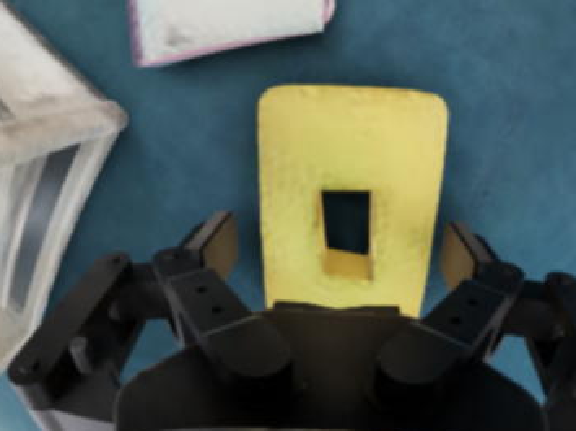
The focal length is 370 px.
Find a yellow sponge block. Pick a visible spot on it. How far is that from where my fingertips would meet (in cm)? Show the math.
Where the fingertips would meet: pixel (339, 232), depth ≈ 15.2 cm
Yellow sponge block: pixel (329, 150), depth ≈ 13.3 cm
Forward = object depth - fingertip depth = 13.3 - 15.2 = -1.9 cm
Right of the fingertips ≈ -0.4 cm
Down from the fingertips ≈ -3.1 cm
Total distance = √(forward² + right² + down²) = √((-1.9)² + (-0.4)² + (-3.1)²) = 3.7 cm
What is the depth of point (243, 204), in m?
0.168
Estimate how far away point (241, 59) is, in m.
0.145
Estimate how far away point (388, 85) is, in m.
0.147
